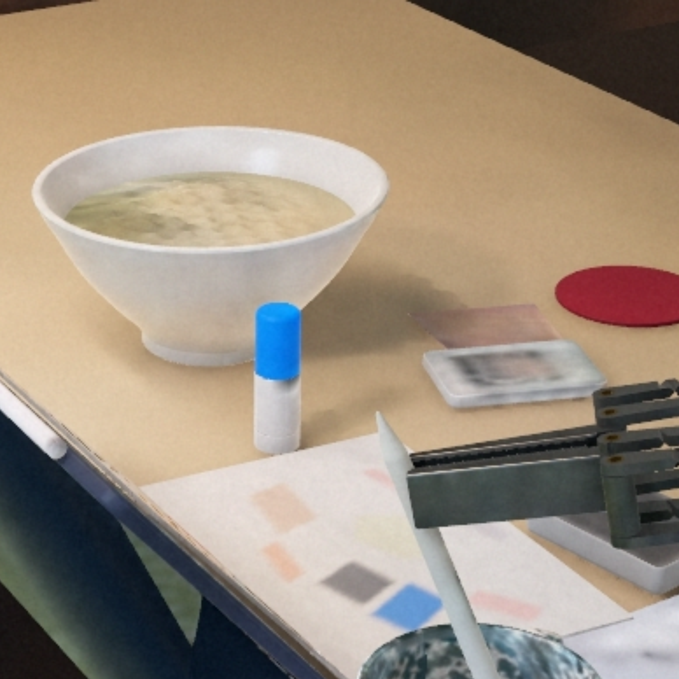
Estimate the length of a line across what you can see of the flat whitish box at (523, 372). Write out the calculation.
Physical size ~ 9.5 cm
Opposite edges: (432, 380), (596, 366)
Size in pixels = sqrt((596 - 432)**2 + (380 - 366)**2) = 165 px
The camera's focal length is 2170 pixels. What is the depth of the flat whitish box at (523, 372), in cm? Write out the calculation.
Depth = focal length * physical size / size in pixels = 2170 * 9.5 / 165 = 124.9 cm
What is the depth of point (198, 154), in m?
1.35
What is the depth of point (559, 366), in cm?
123.7
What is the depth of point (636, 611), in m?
1.01
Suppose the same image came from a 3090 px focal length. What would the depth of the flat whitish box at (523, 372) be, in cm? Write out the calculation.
Depth = focal length * physical size / size in pixels = 3090 * 9.5 / 165 = 177.9 cm
